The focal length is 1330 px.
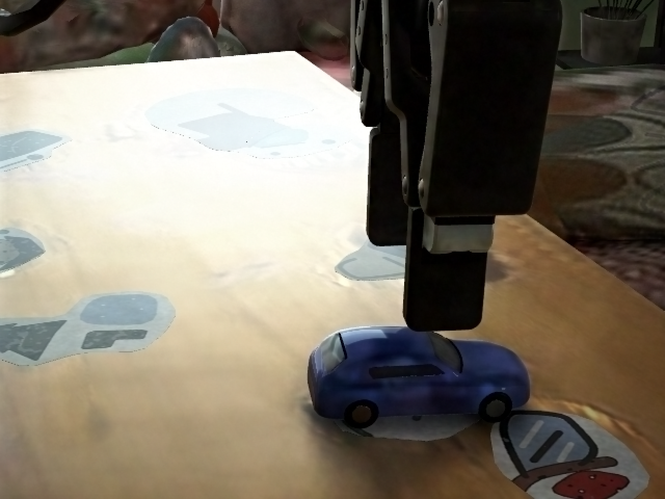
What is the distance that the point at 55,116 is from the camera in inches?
26.46

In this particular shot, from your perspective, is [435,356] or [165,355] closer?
[435,356]

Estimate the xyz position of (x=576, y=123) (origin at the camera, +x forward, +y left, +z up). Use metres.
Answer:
(1.719, -0.315, 0.163)

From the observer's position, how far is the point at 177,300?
1.578ft

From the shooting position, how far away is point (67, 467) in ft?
1.243

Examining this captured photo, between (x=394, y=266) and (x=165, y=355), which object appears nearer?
(x=165, y=355)

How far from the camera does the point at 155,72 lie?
753mm

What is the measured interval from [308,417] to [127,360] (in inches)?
2.71

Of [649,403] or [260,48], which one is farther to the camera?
[260,48]

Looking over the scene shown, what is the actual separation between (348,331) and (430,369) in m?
0.030

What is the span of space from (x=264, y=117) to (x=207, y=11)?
54.09 inches

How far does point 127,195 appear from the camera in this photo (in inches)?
22.64

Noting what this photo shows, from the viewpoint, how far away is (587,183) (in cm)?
166.6

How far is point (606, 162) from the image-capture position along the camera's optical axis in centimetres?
168.1

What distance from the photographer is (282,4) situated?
208.2cm

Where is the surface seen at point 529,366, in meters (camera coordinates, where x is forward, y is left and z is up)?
(0.444, -0.066, -0.039)

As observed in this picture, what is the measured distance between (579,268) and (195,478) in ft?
0.670
